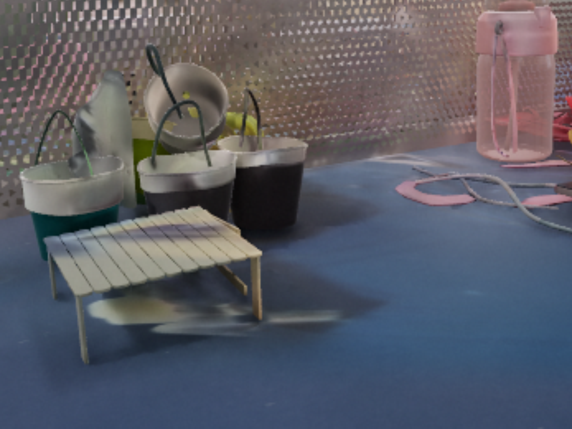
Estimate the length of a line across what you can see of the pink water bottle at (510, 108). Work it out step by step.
Actual span ≈ 8.3 cm
Endpoints: (476, 108), (553, 108)
Span in pixels = 553 - 476 = 77 px
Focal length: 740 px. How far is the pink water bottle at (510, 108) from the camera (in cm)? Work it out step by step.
Distance = focal length · actual span / span in pixels = 740 · 8.3 / 77 = 79.8 cm
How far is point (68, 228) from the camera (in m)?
0.52
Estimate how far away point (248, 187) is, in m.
0.59
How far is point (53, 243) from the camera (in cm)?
47.6
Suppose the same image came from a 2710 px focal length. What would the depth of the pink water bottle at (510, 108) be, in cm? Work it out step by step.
Distance = focal length · actual span / span in pixels = 2710 · 8.3 / 77 = 292.1 cm
